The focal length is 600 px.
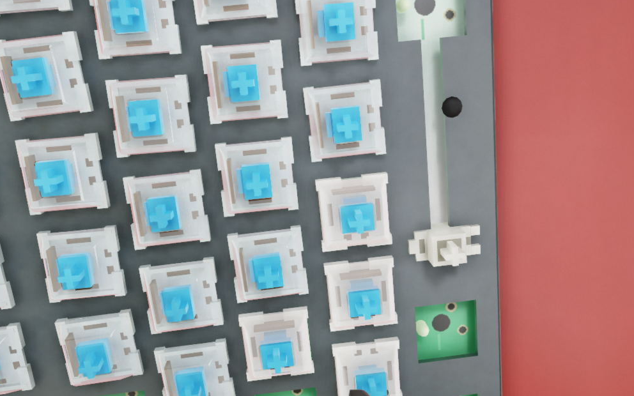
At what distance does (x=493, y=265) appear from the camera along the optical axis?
0.434 ft

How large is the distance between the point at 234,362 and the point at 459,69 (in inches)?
3.13

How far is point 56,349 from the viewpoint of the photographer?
130mm

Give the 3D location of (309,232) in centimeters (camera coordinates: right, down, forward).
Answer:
(-0.2, 0.7, 12.8)

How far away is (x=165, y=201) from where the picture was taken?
118 mm

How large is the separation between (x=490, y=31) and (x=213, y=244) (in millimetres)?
72

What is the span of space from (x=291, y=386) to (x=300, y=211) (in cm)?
4.1

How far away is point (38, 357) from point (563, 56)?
0.445 ft

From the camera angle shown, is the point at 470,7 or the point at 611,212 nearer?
the point at 470,7

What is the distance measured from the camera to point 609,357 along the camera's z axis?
15.5cm

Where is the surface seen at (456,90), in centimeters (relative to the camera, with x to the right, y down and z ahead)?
(2.9, -2.2, 12.3)

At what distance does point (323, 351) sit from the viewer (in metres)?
0.134

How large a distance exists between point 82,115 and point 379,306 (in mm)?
71

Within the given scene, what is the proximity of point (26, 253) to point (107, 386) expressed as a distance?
3.4 cm

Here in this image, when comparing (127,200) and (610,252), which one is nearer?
(127,200)

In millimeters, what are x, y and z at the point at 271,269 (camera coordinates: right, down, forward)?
(-9, 15, 122)

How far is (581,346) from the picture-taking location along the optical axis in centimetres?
15.5

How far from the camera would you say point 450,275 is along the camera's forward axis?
13.2 centimetres

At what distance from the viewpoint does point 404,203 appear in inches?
5.03

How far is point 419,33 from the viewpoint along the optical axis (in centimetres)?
12.5
